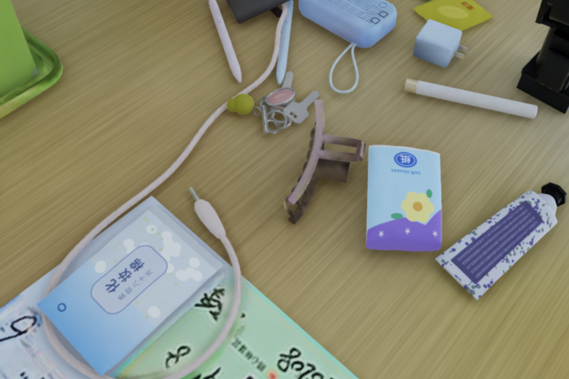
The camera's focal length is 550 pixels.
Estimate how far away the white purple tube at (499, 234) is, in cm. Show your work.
Physical size ≈ 4.3 cm
Endpoints: (486, 220), (521, 256)
Apparent size = √((521 - 486)² + (256 - 220)²) = 50 px
Depth = focal length · physical size / apparent size = 550 · 4.3 / 50 = 47.3 cm
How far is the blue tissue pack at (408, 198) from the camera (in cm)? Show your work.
Physical size ≈ 6.4 cm
Endpoints: (367, 197), (441, 199)
Apparent size = √((441 - 367)² + (199 - 197)²) = 74 px
Depth = focal length · physical size / apparent size = 550 · 6.4 / 74 = 47.6 cm
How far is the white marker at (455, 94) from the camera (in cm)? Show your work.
Physical size ≈ 13.8 cm
Endpoints: (405, 84), (536, 112)
Apparent size = √((536 - 405)² + (112 - 84)²) = 134 px
Depth = focal length · physical size / apparent size = 550 · 13.8 / 134 = 56.6 cm
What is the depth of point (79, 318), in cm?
41.0
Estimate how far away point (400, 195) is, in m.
0.468
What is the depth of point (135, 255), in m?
0.443
